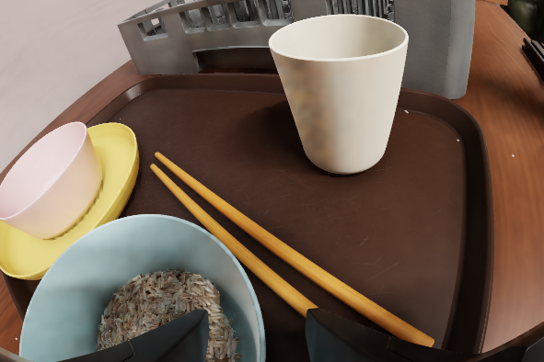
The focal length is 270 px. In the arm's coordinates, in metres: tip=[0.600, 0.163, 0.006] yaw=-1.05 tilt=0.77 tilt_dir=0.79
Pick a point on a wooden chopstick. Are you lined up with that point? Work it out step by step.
Wooden chopstick: pixel (254, 265)
Where the gripper would land if lowered vertically: (261, 329)
Offset right in the image ≈ -0.008 m
Offset up in the image ≈ 0.039 m
Image right, in the arm's axes = (cos(yaw), sin(yaw)) = (cos(-1.05), sin(-1.05)) = (0.498, -0.867)
Image up, in the arm's axes = (-sin(yaw), cos(yaw)) = (0.867, 0.498)
Move = offset right × image right + offset up × image up = -0.008 × (0.498, -0.867) + 0.039 × (0.867, 0.498) = (0.030, 0.026) m
Target = tip + move = (0.600, 0.163) + (0.030, 0.026) = (0.630, 0.189) m
Distance to move = √(0.030² + 0.026²) = 0.040 m
Lined up (within 0.02 m)? 0.040 ≥ 0.02, so no
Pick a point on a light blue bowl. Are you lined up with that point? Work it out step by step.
Light blue bowl: pixel (108, 258)
Where the gripper would land if lowered vertically: (261, 329)
Offset right in the image ≈ -0.084 m
Offset up in the image ≈ 0.037 m
Image right, in the arm's axes = (cos(yaw), sin(yaw)) = (cos(-1.05), sin(-1.05)) = (0.498, -0.867)
Image up, in the arm's axes = (-sin(yaw), cos(yaw)) = (0.867, 0.498)
Move = offset right × image right + offset up × image up = -0.084 × (0.498, -0.867) + 0.037 × (0.867, 0.498) = (-0.010, 0.091) m
Target = tip + move = (0.600, 0.163) + (-0.010, 0.091) = (0.590, 0.254) m
Distance to move = √((-0.010)² + 0.091²) = 0.092 m
Lined up (within 0.02 m)? 0.092 ≥ 0.02, so no
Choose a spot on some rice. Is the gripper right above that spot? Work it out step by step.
Rice: pixel (110, 320)
Where the gripper would land if lowered vertically: (261, 329)
Offset right in the image ≈ -0.090 m
Offset up in the image ≈ 0.006 m
Image right, in the arm's axes = (cos(yaw), sin(yaw)) = (cos(-1.05), sin(-1.05)) = (0.498, -0.867)
Image up, in the arm's axes = (-sin(yaw), cos(yaw)) = (0.867, 0.498)
Move = offset right × image right + offset up × image up = -0.090 × (0.498, -0.867) + 0.006 × (0.867, 0.498) = (-0.040, 0.081) m
Target = tip + move = (0.600, 0.163) + (-0.040, 0.081) = (0.560, 0.244) m
Distance to move = √((-0.040)² + 0.081²) = 0.090 m
Lined up (within 0.02 m)? 0.090 ≥ 0.02, so no
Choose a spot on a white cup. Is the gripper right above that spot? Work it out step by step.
White cup: pixel (334, 68)
Where the gripper would land if lowered vertically: (261, 329)
Offset right in the image ≈ 0.044 m
Offset up in the image ≈ 0.085 m
Image right, in the arm's axes = (cos(yaw), sin(yaw)) = (cos(-1.05), sin(-1.05)) = (0.498, -0.867)
Image up, in the arm's axes = (-sin(yaw), cos(yaw)) = (0.867, 0.498)
Move = offset right × image right + offset up × image up = 0.044 × (0.498, -0.867) + 0.085 × (0.867, 0.498) = (0.096, 0.004) m
Target = tip + move = (0.600, 0.163) + (0.096, 0.004) = (0.696, 0.167) m
Distance to move = √(0.096² + 0.004²) = 0.096 m
Lined up (within 0.02 m)? 0.096 ≥ 0.02, so no
